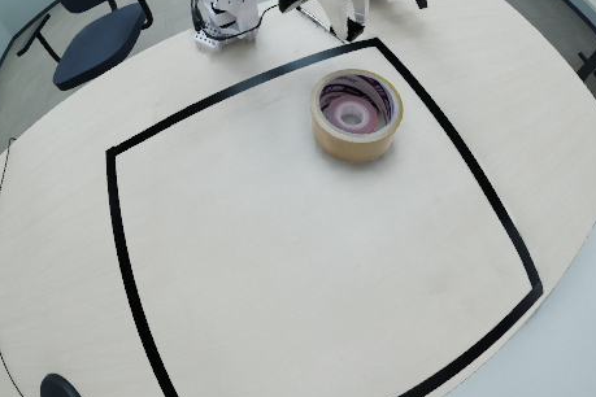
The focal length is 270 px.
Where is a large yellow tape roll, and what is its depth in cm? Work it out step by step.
Pixel: (335, 138)
Opposite edges: (310, 115), (402, 115)
Apparent size = 402 - 310 = 92 px
True size: about 9.1 cm
Distance = focal length * true size / apparent size = 270 * 9.1 / 92 = 26.7 cm
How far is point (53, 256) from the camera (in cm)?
23.9
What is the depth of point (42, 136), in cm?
31.8
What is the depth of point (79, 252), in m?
0.243
